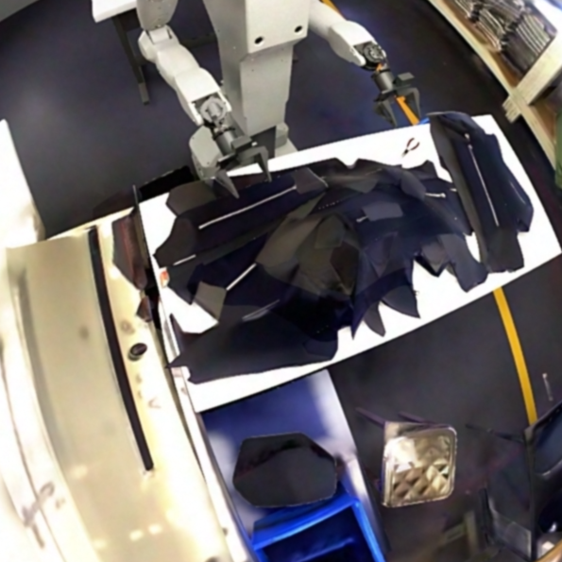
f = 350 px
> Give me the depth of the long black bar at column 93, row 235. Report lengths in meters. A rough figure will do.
1.00 m
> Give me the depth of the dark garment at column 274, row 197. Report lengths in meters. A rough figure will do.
0.95 m
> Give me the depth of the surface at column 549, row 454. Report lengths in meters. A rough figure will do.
1.05 m
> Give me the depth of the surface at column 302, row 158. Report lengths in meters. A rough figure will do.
1.02 m
